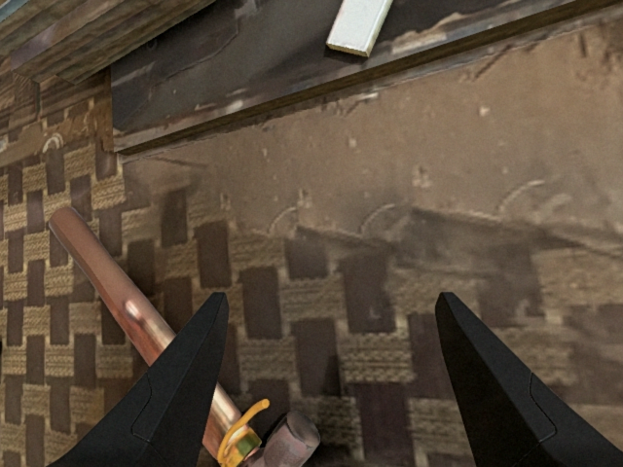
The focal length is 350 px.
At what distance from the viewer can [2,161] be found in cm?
39.2

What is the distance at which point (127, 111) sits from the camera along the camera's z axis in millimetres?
291

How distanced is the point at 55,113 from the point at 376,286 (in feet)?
1.215

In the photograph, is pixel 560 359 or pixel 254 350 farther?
pixel 254 350

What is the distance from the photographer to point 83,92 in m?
0.340

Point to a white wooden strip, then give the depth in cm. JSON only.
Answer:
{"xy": [355, 16], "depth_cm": 20.3}

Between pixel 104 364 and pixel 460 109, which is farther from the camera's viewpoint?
pixel 104 364

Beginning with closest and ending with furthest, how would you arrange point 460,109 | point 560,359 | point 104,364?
point 560,359 < point 460,109 < point 104,364

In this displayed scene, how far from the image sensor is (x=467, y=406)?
0.102 m

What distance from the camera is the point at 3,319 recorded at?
14.41 inches

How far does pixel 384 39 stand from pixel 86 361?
349 millimetres

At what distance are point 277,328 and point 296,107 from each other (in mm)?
151

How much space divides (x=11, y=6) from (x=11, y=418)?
370 mm

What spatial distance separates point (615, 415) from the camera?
15.7cm

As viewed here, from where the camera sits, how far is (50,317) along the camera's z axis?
334 millimetres

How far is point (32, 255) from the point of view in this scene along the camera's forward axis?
354mm

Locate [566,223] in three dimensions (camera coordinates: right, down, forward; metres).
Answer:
(0.126, -0.005, 0.170)

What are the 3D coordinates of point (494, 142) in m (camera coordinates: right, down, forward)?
(0.099, -0.049, 0.186)
